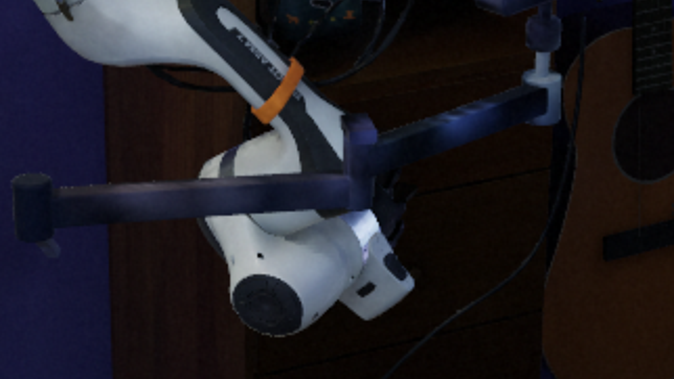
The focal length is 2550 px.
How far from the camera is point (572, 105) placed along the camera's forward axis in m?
3.14

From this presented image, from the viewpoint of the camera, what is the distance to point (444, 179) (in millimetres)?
2741

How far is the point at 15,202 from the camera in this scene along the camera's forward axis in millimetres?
1897

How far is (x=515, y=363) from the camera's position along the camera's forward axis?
9.470 feet

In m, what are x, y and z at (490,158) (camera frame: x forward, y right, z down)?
(2.758, 0.167, -0.034)

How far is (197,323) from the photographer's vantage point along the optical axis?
2841mm

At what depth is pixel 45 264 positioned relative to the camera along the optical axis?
305.3 centimetres

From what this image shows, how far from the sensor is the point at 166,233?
287.9 centimetres

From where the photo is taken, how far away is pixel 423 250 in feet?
9.07

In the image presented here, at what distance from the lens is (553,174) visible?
3220 millimetres
